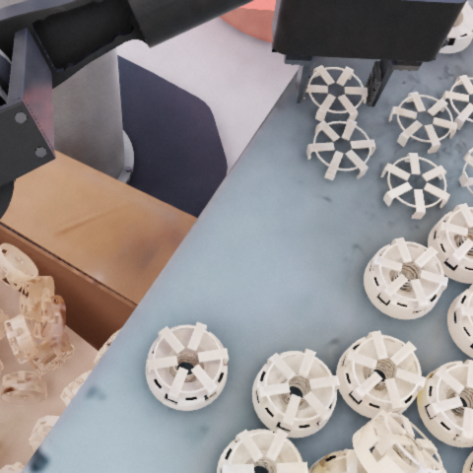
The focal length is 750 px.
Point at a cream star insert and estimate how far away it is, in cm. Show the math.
Position in the image: (155, 363)
Edge pixels: (147, 367), (227, 355)
Apparent size = √((227 − 147)² + (367 − 355)²) = 81 px
Actual size ≈ 6.3 cm
Distance = focal length × actual size / apparent size = 750 × 6.3 / 81 = 58.3 cm
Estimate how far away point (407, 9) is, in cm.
59.6
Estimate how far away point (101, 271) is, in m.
1.043
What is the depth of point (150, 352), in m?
0.598
